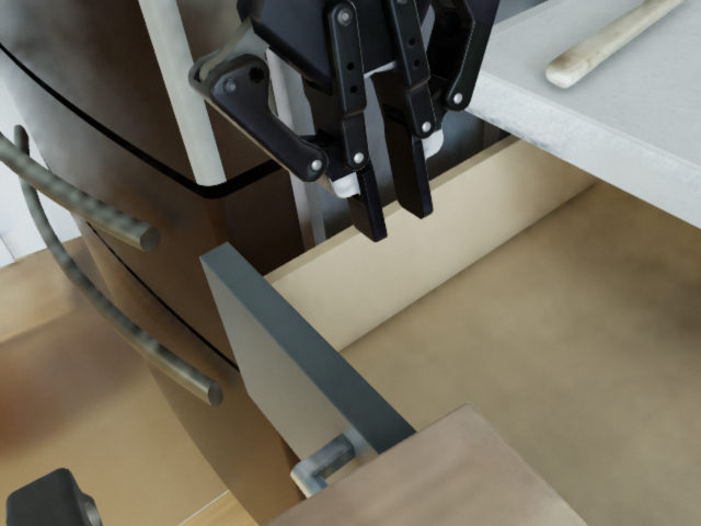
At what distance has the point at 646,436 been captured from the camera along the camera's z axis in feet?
1.52

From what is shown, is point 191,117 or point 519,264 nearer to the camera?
point 191,117

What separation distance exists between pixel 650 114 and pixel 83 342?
143.6 centimetres

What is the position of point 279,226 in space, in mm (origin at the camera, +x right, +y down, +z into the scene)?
(-57, -29, 524)

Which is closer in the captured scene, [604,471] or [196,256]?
[604,471]

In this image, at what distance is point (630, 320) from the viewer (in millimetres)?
541

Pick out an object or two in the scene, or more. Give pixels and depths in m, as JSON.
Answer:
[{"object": "wooden turner", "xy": [590, 46], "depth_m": 0.468}]

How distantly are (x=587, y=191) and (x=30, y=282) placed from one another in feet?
5.03

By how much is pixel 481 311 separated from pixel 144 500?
0.94 metres

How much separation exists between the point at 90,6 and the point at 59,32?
87mm

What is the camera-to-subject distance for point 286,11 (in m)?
0.23

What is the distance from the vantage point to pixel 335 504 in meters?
0.27

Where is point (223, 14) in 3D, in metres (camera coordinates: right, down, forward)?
(-0.078, -0.153, 0.403)

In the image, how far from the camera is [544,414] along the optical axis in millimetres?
486

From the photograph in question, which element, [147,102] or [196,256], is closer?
[147,102]

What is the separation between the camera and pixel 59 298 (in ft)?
5.50

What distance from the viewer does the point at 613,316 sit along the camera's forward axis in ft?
1.79

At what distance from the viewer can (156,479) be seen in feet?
4.18
